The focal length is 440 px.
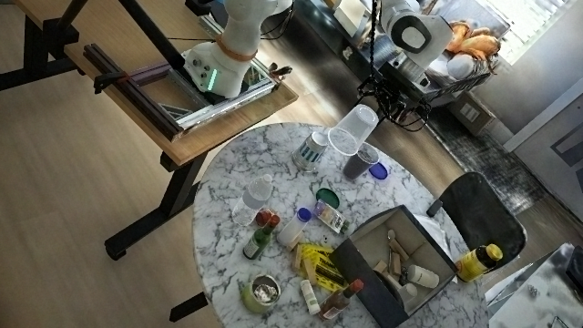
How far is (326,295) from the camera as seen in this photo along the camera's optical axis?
1.25 metres

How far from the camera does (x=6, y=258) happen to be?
1.65m

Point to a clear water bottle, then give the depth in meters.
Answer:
(262, 192), 1.166 meters

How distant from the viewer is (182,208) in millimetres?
1985

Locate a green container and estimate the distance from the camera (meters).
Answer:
[255,296], 1.083 meters

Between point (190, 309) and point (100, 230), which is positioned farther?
point (100, 230)

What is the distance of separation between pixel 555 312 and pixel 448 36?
1367mm

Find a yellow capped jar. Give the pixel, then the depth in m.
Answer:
[480, 260], 1.463 m

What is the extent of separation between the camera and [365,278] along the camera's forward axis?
1.25 meters

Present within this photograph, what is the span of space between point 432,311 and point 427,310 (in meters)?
0.02

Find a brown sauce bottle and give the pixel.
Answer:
(335, 305)

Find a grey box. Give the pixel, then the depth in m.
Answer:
(362, 245), 1.429 m

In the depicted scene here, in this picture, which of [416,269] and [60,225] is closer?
[416,269]

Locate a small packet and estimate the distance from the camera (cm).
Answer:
(331,220), 141.4 cm

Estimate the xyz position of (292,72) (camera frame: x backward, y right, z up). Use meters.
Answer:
(-3.273, 0.010, 0.675)

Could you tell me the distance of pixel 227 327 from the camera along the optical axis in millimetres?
1067

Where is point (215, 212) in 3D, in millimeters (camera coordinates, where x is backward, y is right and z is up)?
(-1261, -216, -138)

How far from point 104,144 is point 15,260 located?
0.68 metres

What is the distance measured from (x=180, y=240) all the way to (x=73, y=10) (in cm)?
114.3

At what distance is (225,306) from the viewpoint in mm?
1098

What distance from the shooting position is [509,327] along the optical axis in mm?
1698

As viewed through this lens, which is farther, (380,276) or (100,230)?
(100,230)

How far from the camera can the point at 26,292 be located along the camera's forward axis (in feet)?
5.26
